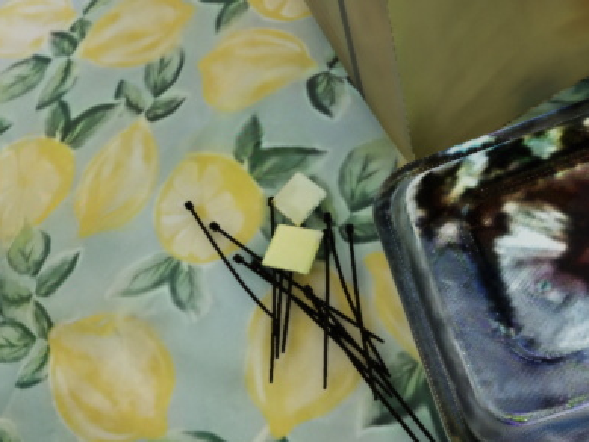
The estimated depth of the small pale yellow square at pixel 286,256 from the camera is 358 mm.
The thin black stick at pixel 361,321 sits 331 mm from the camera.
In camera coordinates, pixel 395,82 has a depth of 310 mm.
